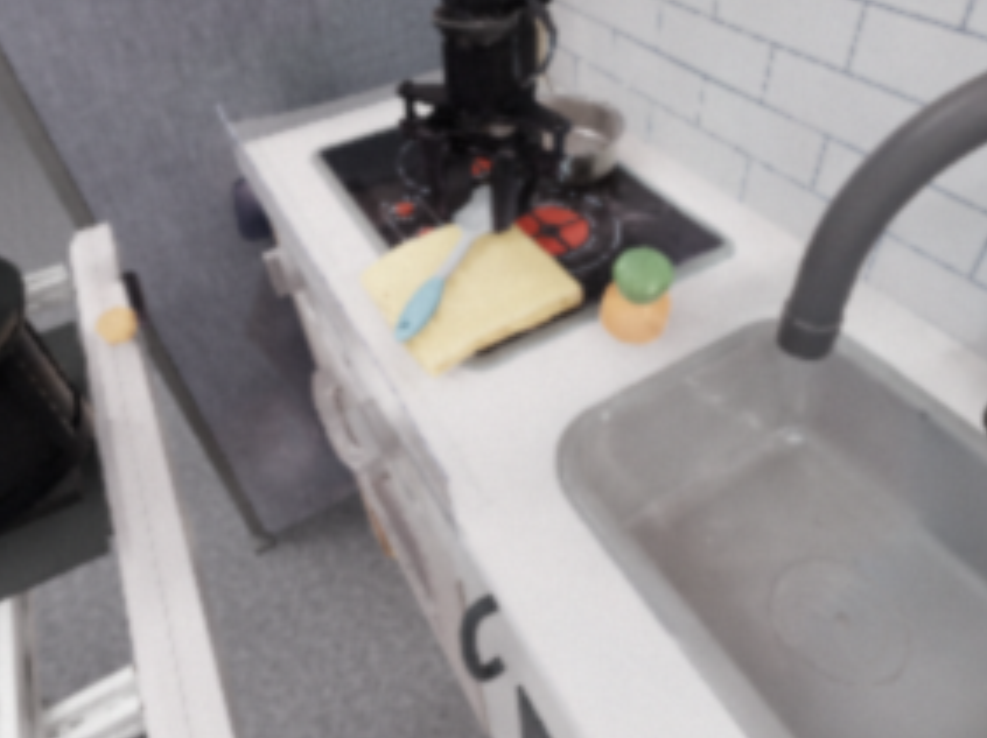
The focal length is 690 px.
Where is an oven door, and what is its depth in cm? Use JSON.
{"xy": [323, 386], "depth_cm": 56.8}
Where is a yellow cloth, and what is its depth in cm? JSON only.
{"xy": [505, 274], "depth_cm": 40.5}
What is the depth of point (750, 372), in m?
0.381
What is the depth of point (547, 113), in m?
0.332
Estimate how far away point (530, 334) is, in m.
0.386
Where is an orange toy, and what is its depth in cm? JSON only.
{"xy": [642, 323], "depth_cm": 36.8}
